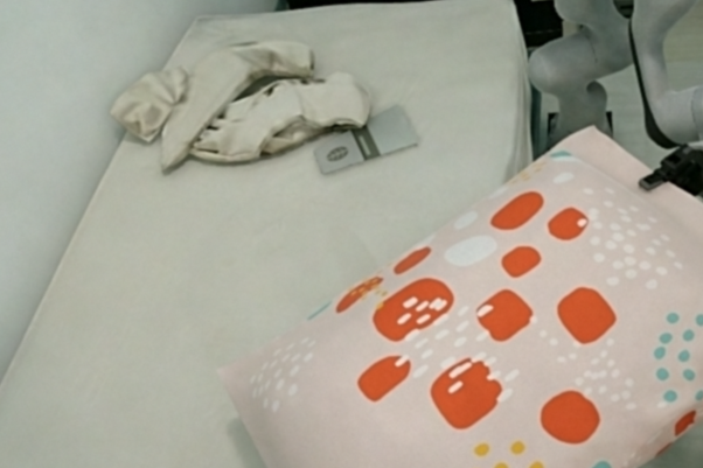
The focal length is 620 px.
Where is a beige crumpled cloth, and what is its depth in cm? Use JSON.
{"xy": [293, 120], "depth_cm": 131.7}
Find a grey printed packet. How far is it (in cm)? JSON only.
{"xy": [328, 155], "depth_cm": 127.9}
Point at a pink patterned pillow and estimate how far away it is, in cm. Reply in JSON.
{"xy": [413, 446], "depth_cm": 66.1}
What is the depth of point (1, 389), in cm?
111.9
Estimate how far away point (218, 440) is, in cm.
99.8
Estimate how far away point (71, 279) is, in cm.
122.6
